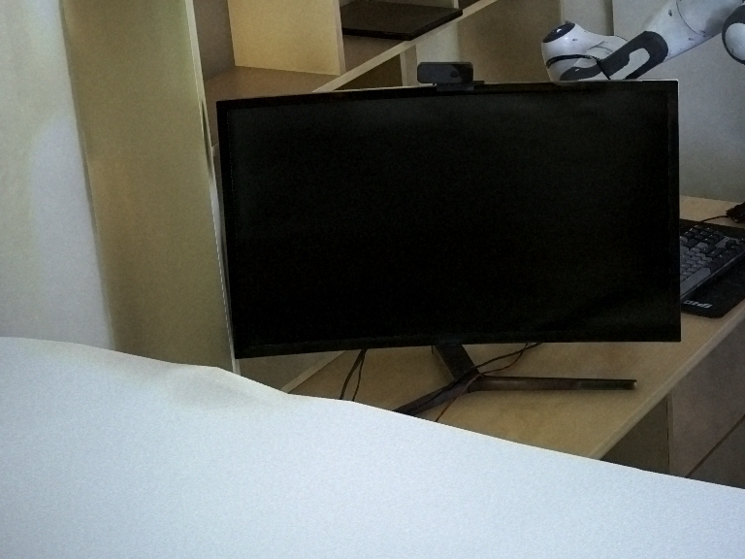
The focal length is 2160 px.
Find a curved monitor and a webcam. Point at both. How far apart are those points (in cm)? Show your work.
Curved monitor: pixel (561, 257), depth ≈ 346.0 cm
Webcam: pixel (444, 76), depth ≈ 338.9 cm
Offset in the image plane ≈ 34.2 cm
Depth offset = 346.0 - 338.9 = 7.1 cm
Distance = √(offset in the image plane² + depth offset²) = √(34.2² + 7.1²) = 34.9 cm
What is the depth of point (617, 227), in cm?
343.0
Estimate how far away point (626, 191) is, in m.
3.41
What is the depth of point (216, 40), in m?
3.79
